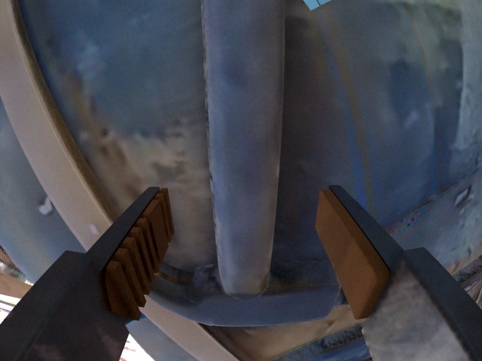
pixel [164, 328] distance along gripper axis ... 0.5 in
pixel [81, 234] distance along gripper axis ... 0.6 in
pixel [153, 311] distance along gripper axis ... 0.5 in
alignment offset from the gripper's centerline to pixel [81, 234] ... left by 3.1 in / down by 1.0 in
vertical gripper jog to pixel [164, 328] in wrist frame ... down by 3.7 in
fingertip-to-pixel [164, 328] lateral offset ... left by 1.9 in
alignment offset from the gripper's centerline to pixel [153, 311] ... left by 2.0 in / down by 3.0 in
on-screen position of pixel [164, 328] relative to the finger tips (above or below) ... below
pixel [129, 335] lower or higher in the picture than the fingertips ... lower
